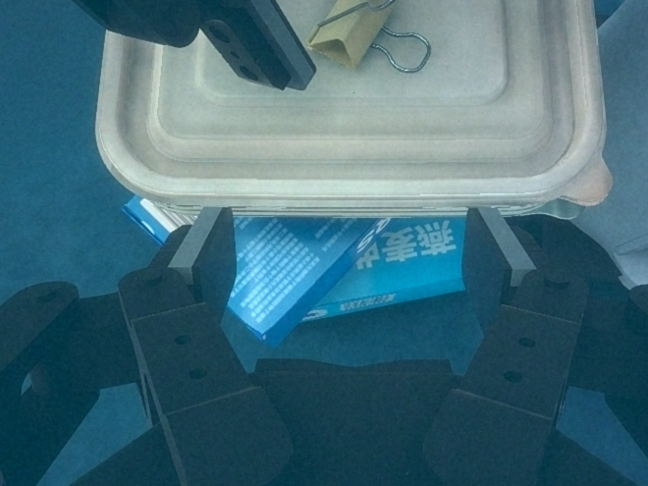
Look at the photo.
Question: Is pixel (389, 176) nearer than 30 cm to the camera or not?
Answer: yep

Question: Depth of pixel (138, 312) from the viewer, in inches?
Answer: Approximately 4.1 in.

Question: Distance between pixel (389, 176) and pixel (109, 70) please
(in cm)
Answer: About 10.5 cm, straight-line.

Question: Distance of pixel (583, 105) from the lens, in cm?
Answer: Maybe 20.1 cm.

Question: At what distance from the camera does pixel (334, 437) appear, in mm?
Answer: Close to 78 mm.

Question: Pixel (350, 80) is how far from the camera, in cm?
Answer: Roughly 20.2 cm.

